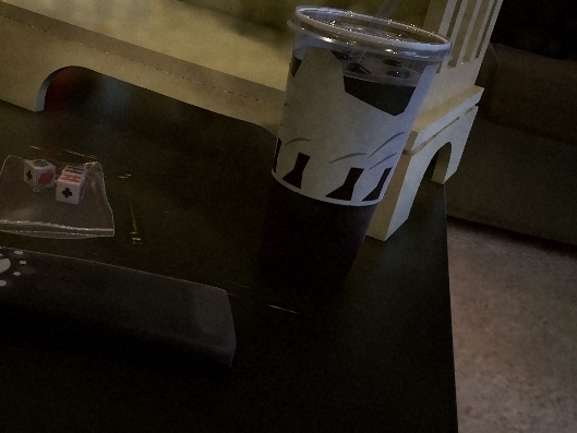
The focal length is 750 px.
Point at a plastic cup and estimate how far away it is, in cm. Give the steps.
Pixel: (367, 110)
Opposite edges: (274, 152), (390, 177)
Size in pixels = sqrt((390 - 274)^2 + (177 - 152)^2) = 119 px
Actual size ≈ 7.0 cm
Distance = focal length * actual size / size in pixels = 750 * 7.0 / 119 = 44.1 cm
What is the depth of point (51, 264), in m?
0.370
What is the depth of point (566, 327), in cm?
142.4
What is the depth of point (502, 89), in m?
1.643
